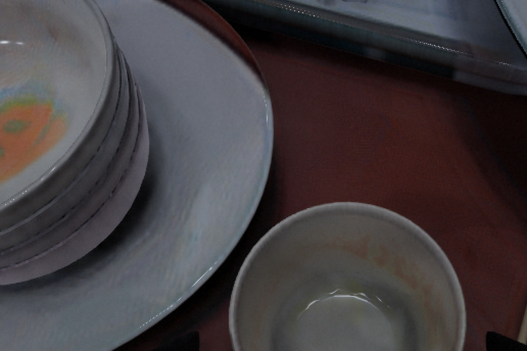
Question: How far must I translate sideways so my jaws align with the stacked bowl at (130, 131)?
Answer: The left/right gap between the gripper fingers and the stacked bowl at (130, 131) measures 7.4 centimetres left.

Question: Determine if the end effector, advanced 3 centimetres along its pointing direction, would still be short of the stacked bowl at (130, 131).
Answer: No.

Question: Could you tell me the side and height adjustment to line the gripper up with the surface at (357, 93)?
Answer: To point right at the surface at (357, 93), I need to shift 1.0 centimetres right and 7.9 centimetres up.

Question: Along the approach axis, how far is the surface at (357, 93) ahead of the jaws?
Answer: Depth-wise, along the approach, the surface at (357, 93) lies in front of the fingers by 10.9 centimetres.

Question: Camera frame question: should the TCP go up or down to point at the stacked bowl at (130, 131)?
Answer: From the wrist cam's viewpoint, getting the tool on the stacked bowl at (130, 131) means going up.

